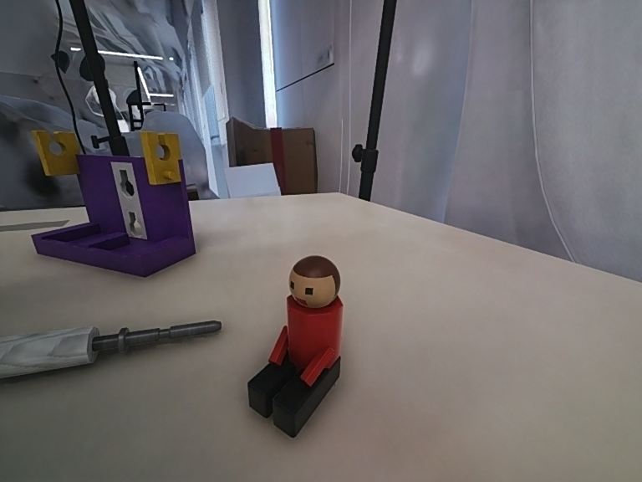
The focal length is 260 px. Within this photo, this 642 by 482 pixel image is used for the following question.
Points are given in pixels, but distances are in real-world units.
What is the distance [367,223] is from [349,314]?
169mm

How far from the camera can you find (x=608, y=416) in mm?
81

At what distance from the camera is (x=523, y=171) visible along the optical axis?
0.292 meters

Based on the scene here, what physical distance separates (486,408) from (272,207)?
303mm

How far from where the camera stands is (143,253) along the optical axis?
0.507ft

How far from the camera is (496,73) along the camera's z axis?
0.297 metres

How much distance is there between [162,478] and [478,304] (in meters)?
0.144

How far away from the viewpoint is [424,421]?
0.078 metres

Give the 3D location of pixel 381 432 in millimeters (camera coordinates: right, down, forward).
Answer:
(17, 54, 74)

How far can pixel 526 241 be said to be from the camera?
31.1 cm

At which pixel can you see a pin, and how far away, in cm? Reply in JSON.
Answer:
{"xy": [72, 344], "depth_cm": 8.8}

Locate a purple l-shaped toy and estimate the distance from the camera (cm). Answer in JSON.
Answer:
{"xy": [165, 200], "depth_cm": 18.0}

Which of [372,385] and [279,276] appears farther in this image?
[279,276]

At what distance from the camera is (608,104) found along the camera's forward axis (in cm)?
21.5

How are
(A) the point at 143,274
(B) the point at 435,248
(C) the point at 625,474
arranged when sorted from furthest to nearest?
(B) the point at 435,248 > (A) the point at 143,274 > (C) the point at 625,474

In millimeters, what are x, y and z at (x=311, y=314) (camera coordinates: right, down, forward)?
(-3, 21, 75)

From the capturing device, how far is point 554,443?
73mm

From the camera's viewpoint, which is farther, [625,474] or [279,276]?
[279,276]

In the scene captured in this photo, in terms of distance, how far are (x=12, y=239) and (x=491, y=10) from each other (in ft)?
1.675
